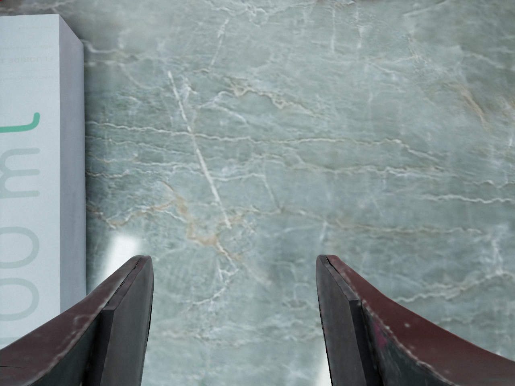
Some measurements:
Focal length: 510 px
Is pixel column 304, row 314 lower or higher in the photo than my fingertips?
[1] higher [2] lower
2

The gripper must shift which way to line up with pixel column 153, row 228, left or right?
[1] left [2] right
1

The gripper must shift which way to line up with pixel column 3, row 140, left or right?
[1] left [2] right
1

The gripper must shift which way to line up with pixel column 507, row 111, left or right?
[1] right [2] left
1

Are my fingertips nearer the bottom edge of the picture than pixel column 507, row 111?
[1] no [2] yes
2

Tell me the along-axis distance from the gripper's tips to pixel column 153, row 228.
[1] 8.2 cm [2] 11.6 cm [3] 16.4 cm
1

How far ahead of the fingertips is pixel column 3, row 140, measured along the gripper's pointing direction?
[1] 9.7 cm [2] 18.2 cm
1

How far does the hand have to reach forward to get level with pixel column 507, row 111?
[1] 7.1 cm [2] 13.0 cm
2

